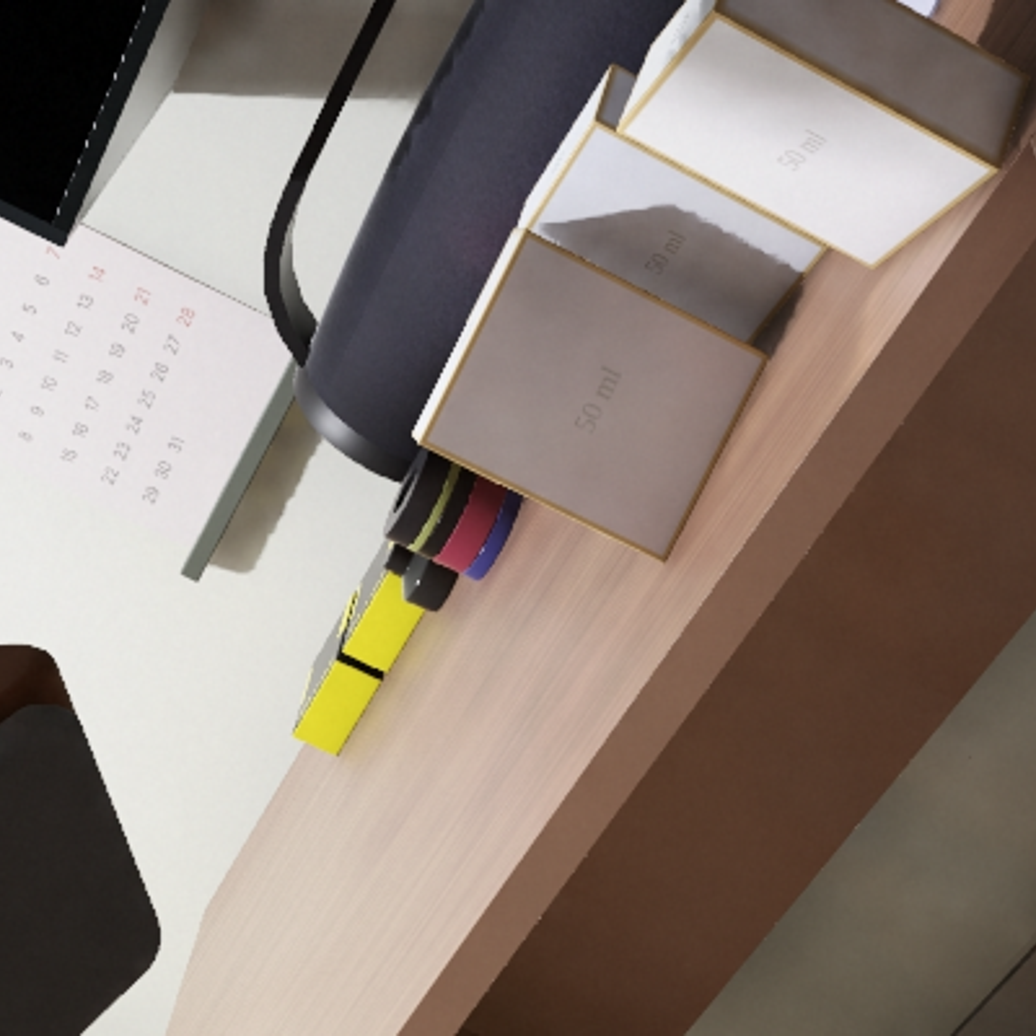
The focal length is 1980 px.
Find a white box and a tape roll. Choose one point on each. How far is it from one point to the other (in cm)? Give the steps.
White box: pixel (928, 102), depth ~ 73.0 cm
Tape roll: pixel (483, 511), depth ~ 131.1 cm
Difference across the image ~ 24.5 cm
Depth difference = 131.1 - 73.0 = 58.1 cm
Distance = sqrt(difference across the image**2 + depth difference**2) = sqrt(24.5**2 + 58.1**2) = 63.1 cm
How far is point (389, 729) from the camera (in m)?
1.41
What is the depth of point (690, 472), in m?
0.91
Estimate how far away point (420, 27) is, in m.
1.43
